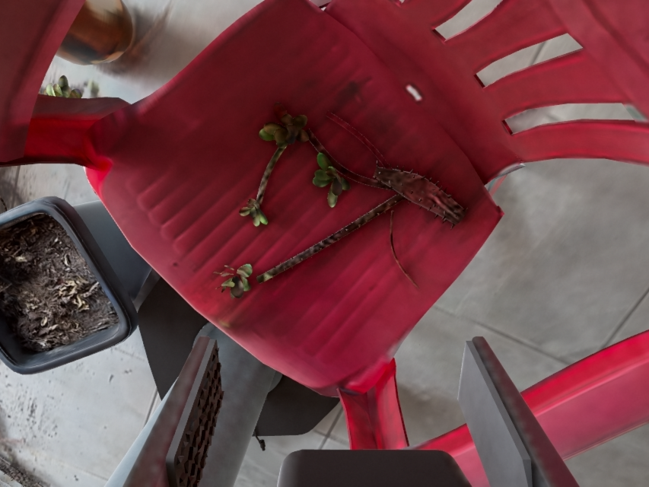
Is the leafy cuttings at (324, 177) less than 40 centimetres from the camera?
no
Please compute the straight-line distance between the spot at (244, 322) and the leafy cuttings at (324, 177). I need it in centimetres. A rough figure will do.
21
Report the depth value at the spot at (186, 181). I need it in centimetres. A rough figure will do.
57
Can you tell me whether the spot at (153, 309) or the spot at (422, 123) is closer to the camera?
spot at (422, 123)
